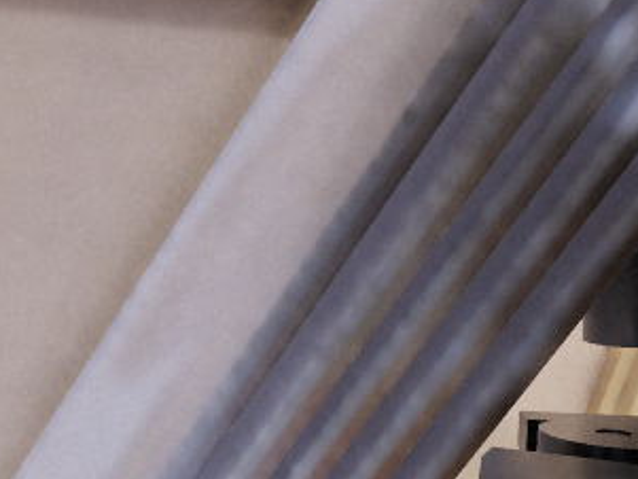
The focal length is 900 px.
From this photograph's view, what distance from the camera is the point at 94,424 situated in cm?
15.3

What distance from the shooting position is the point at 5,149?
0.681 ft

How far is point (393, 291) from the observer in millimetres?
81

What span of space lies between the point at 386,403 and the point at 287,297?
15 mm

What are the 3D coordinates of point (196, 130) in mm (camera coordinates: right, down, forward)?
(-30, -27, 223)

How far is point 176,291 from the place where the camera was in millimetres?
151

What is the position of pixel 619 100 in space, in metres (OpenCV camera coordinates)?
(0.026, -0.012, 0.079)

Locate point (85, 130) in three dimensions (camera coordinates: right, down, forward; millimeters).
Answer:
(-55, -25, 212)

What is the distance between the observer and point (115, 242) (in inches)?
9.00

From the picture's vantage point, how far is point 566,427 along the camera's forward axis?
0.08 meters

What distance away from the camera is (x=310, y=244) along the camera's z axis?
8.5 centimetres

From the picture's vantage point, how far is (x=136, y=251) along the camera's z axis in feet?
0.76

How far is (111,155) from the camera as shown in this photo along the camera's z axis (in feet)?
0.71
